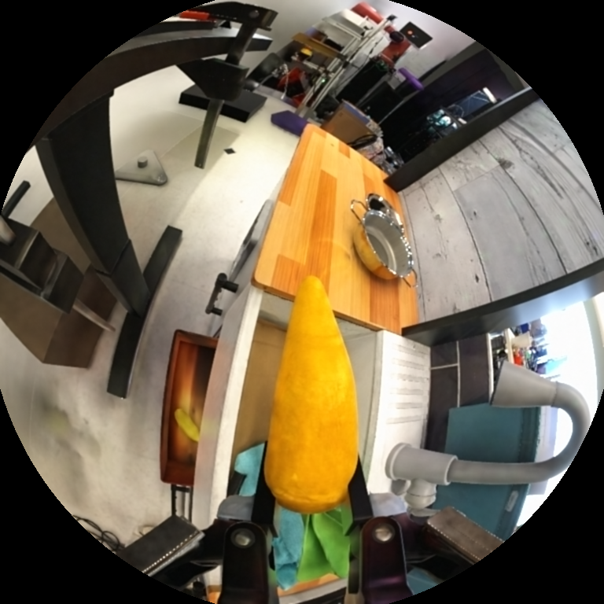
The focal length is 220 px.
finger alignment to the tap lever at x=420, y=504 ... 12 centimeters to the right; 15 centimeters down
Hand cam up/down from the gripper axis for the pot at x=371, y=236 ... Up
fingertip distance (the grey tap at x=521, y=394) ... 15 centimeters
the pot at x=371, y=236 L/R of the gripper ... Right
the pot at x=371, y=236 z distance from camera ... 29 centimeters
